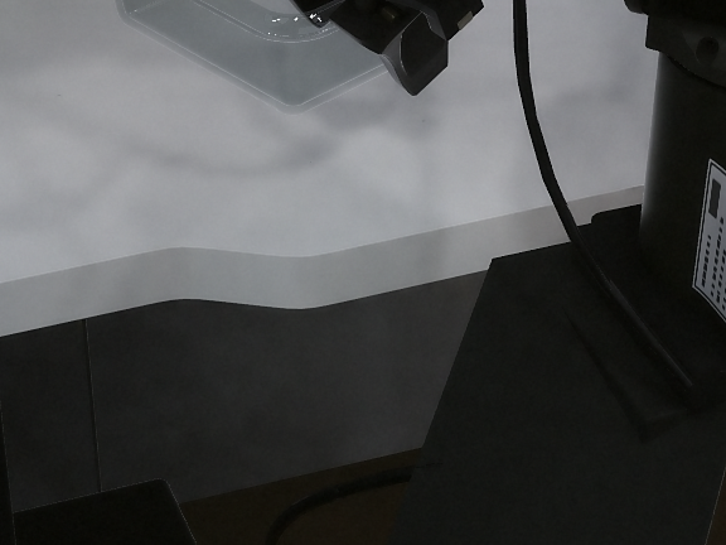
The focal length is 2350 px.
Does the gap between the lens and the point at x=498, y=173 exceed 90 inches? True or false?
false

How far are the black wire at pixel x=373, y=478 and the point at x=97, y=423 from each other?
36.4 inches

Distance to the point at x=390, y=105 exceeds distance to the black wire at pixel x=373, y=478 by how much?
7.3 inches

